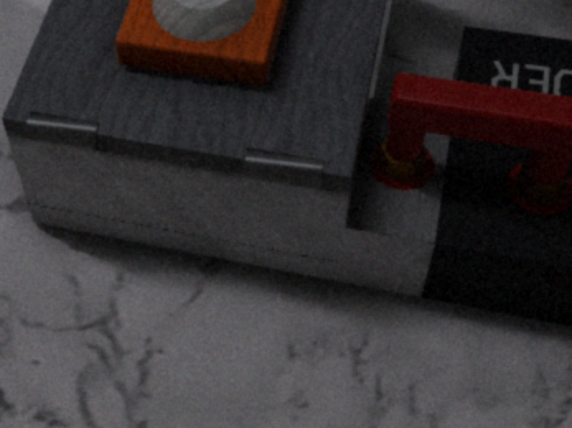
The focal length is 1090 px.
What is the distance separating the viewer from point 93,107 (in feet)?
1.053

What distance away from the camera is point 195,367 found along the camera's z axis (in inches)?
13.51

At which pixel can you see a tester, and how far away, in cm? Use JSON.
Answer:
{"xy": [236, 18], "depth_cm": 32.1}

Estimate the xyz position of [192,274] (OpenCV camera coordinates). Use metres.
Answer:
(-0.031, 0.020, 0.361)

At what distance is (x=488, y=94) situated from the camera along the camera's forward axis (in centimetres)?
31.1

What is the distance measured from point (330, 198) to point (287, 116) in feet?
0.087

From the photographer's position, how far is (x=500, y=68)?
36.6cm

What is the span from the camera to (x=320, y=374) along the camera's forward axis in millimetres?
344

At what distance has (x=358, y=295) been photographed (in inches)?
14.13

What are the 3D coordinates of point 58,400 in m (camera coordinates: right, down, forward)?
(-0.070, 0.058, 0.335)

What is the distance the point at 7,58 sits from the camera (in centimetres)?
40.9

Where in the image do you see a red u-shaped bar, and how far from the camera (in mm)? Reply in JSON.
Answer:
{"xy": [515, 124], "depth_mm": 309}

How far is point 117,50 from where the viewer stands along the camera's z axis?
1.062ft
